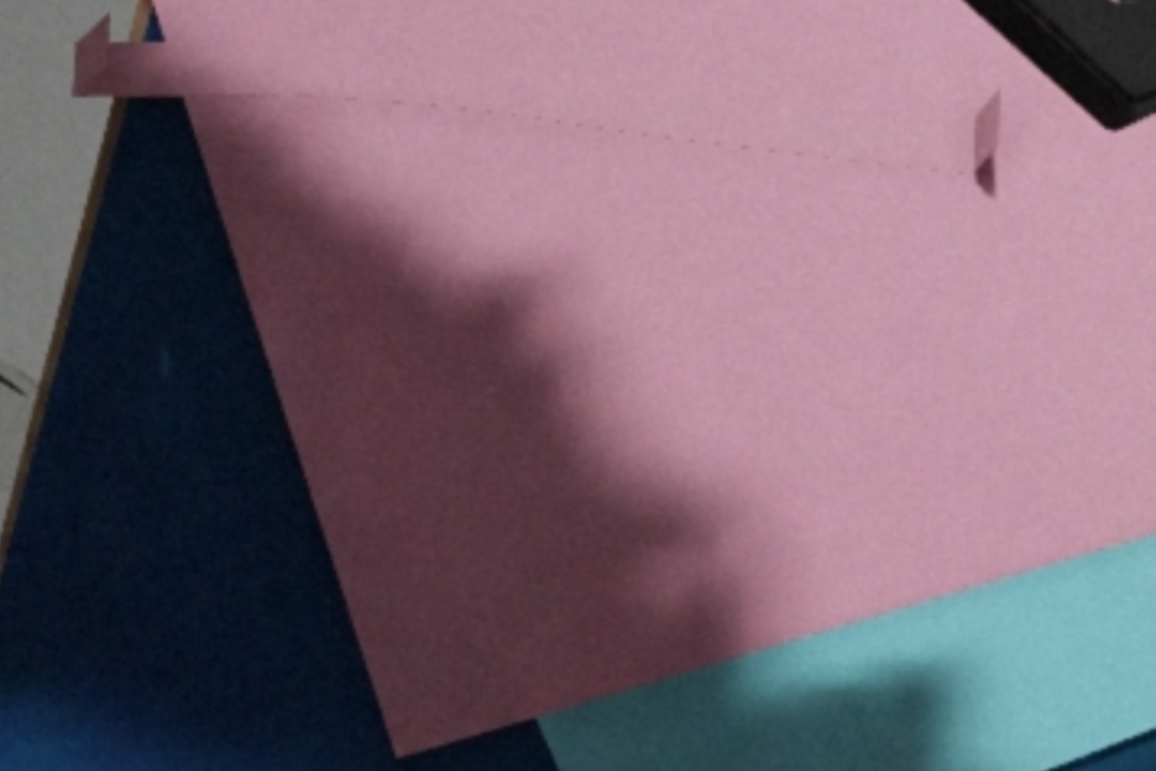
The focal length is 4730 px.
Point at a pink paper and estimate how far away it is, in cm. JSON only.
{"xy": [205, 66], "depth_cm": 99.2}
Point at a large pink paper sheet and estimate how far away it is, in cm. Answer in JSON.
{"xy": [1044, 383], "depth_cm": 96.8}
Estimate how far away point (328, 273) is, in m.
0.97
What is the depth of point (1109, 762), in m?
0.93
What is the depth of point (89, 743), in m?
0.91
